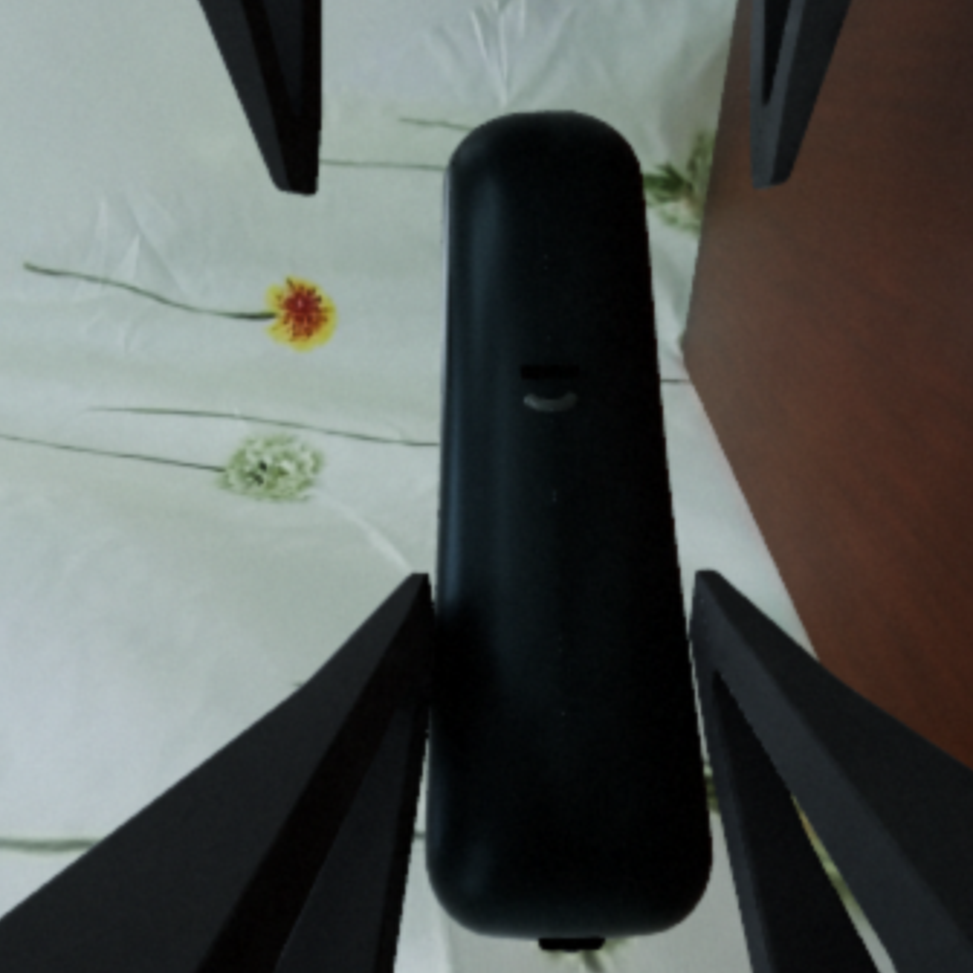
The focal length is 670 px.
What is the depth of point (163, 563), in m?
0.344
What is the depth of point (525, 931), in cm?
9.1
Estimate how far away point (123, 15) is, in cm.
51.2
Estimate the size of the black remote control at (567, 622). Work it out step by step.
Real span ≈ 13.8 cm
Edges: (567, 110), (567, 952)
Span in pixels = 952 - 110 = 842 px
